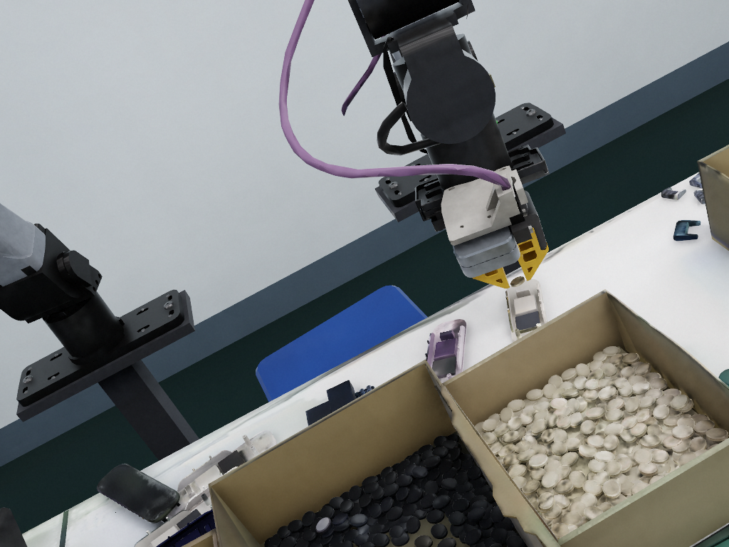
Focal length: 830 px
Depth-wise, the spot at pixel (72, 211) or the black casing located at (123, 476): which comes first?
black casing located at (123, 476)

Which has more distance from the camera: the spot at pixel (604, 419) or the spot at pixel (3, 299)?
spot at pixel (3, 299)

Depth reading at the spot at pixel (490, 540)? Report lengths in centimetres. Round it. Number only.
52

How much distance separates the camera from the spot at pixel (271, 124)? Report lengths in centimetres. Round it. Number only.
221

Camera-to-spot at pixel (461, 152) range? Report lengths in centimetres. Round it. Number only.
61

Find the distance between the spot at pixel (446, 266) and the camera. Report lengths in centimetres. Round it. Number only.
231

